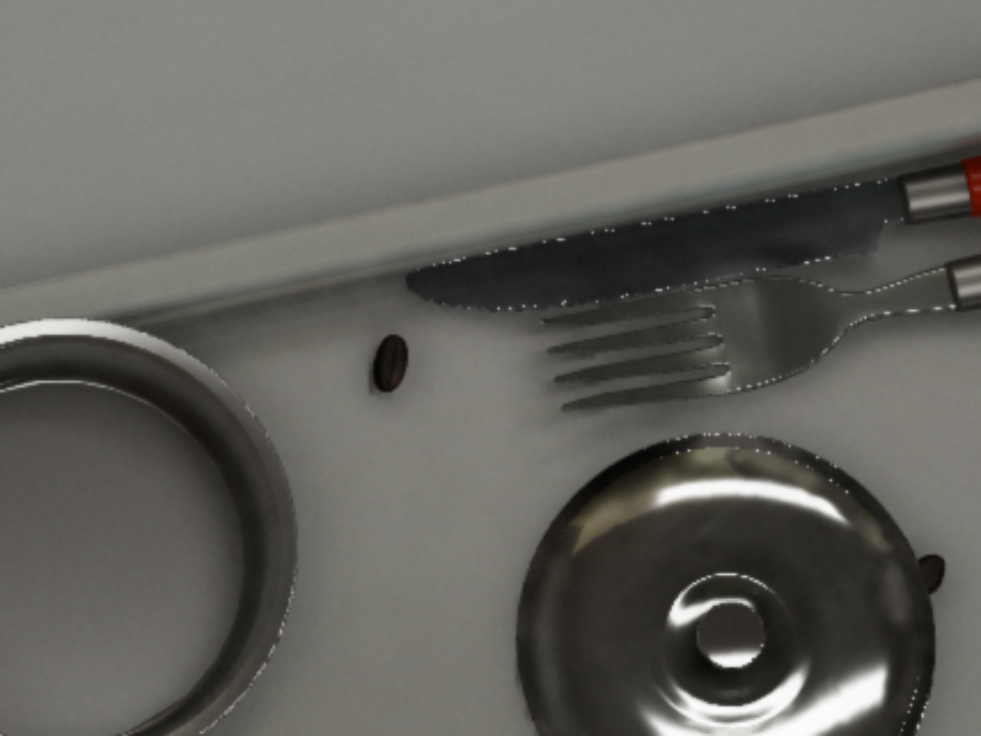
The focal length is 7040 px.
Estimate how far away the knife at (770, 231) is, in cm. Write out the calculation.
True size ≈ 1.6 cm
Edges: (764, 199), (778, 267)
Apparent size = sqrt((778 - 764)^2 + (267 - 199)^2) = 69 px
Depth = focal length * true size / apparent size = 7040 * 1.6 / 69 = 163.2 cm
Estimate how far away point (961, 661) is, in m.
1.565
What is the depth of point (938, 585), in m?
1.564
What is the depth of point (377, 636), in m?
1.558
